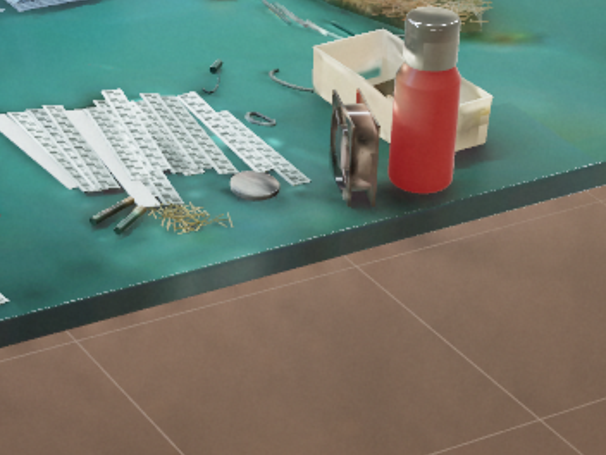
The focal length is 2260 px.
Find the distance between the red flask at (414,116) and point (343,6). About 0.64 m.
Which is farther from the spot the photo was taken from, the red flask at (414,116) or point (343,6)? Point (343,6).
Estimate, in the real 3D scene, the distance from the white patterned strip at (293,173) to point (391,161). About 0.14 m.
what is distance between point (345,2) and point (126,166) About 0.67 m.
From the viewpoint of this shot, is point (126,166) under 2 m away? No.
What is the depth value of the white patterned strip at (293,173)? About 3.12 m.
